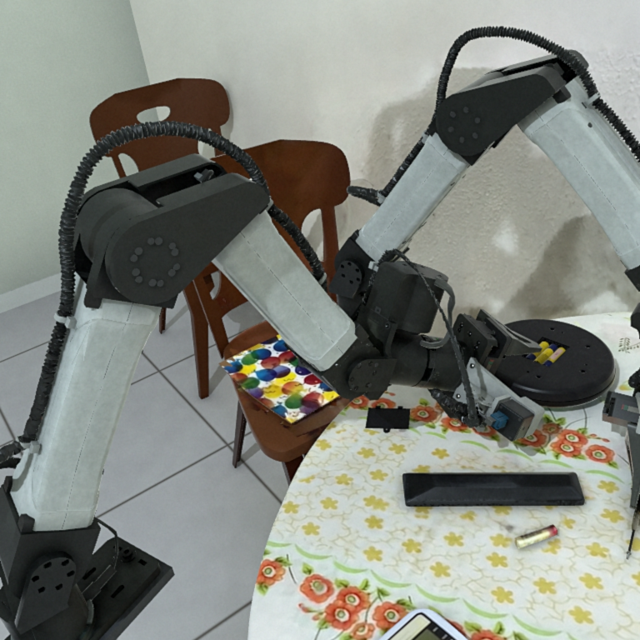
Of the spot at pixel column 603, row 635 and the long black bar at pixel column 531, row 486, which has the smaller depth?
The spot at pixel column 603, row 635.
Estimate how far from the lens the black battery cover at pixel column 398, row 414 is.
Approx. 80.4 centimetres.
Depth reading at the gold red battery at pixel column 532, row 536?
Approx. 63.0 centimetres.
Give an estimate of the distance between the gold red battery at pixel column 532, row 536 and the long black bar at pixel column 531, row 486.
Approx. 5.5 centimetres.
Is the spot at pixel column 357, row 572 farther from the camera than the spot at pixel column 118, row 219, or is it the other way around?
The spot at pixel column 357, row 572.
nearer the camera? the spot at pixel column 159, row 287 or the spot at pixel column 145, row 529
The spot at pixel column 159, row 287.
